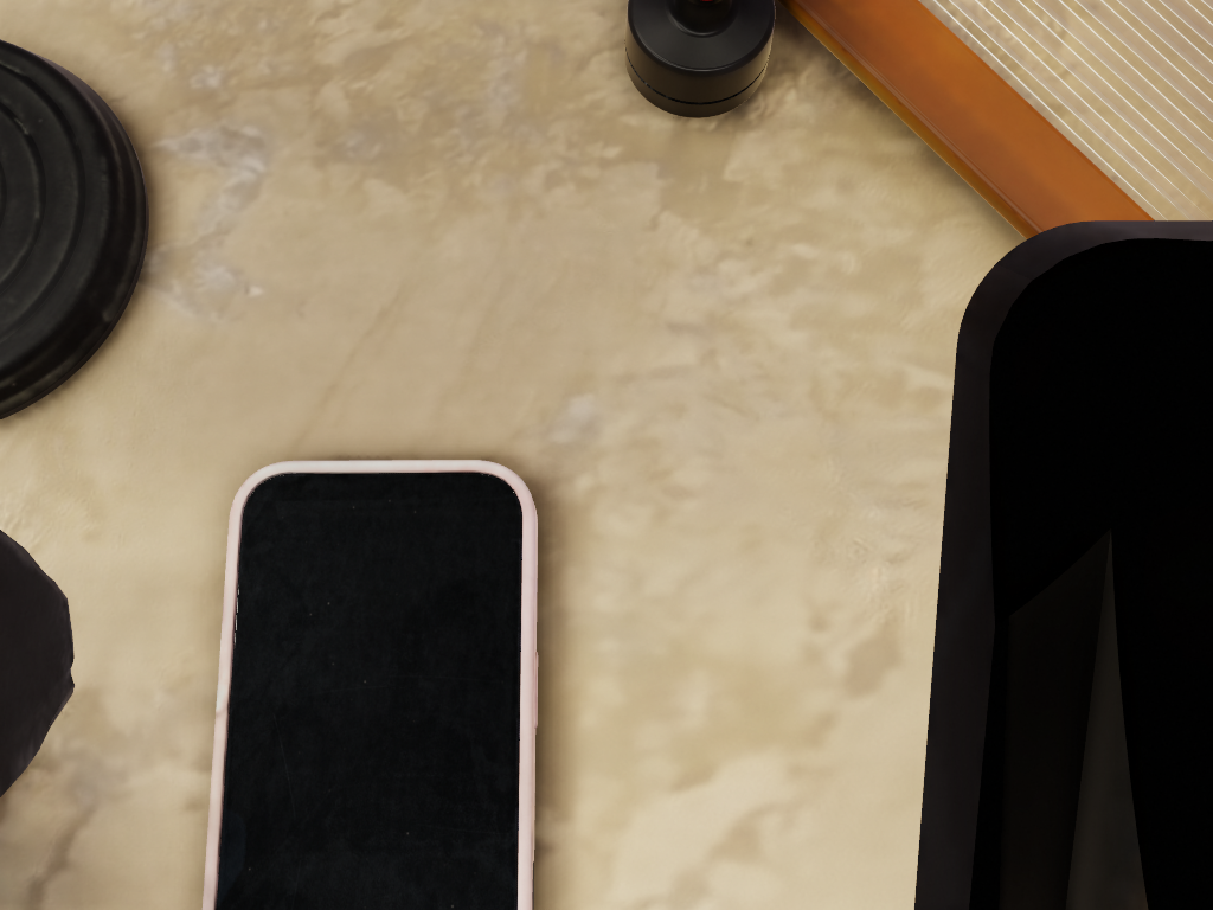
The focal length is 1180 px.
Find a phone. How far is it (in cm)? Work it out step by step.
Location: (310, 799)
Endpoints: (217, 684), (537, 684)
Span in the image = 537 − 217 = 320 px
Physical span ≈ 7.6 cm
Depth = focal length × physical span ÷ span in the image = 1180 × 7.6 ÷ 320 = 28.0 cm
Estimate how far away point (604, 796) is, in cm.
28.9
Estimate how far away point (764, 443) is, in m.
0.31
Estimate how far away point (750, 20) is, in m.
0.31
